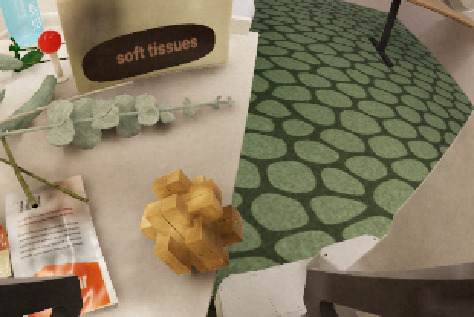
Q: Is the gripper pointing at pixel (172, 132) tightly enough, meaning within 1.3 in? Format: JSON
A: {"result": false}
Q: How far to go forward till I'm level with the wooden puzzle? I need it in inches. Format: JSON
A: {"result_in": 2.0}
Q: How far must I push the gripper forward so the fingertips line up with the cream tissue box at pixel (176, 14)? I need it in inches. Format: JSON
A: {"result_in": 7.2}
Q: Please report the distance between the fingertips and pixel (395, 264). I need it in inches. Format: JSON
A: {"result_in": 8.9}
